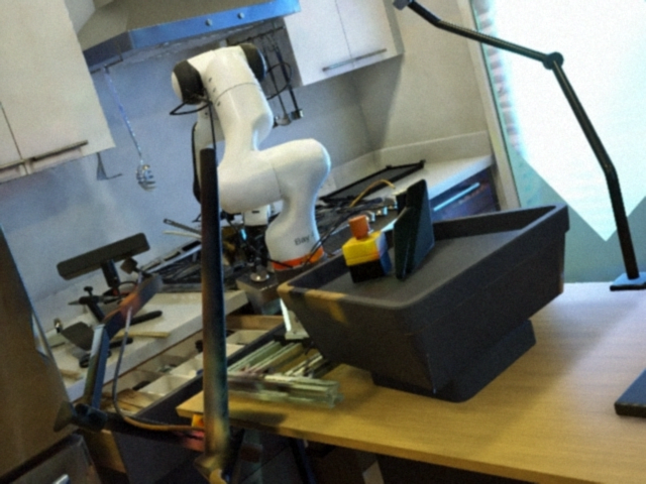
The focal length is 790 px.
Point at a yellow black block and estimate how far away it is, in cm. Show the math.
Location: (362, 248)
Endpoints: (358, 217), (372, 279)
Size in pixels = sqrt((372 - 358)^2 + (279 - 217)^2) = 64 px
Actual size ≈ 11.7 cm
Depth = focal length * actual size / size in pixels = 790 * 11.7 / 64 = 144.4 cm
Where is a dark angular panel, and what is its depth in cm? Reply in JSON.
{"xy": [415, 236], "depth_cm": 145.1}
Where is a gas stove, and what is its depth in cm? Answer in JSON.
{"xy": [196, 255], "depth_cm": 282.6}
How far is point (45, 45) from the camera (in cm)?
224.0
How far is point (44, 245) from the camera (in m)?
2.57
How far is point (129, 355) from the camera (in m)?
2.04
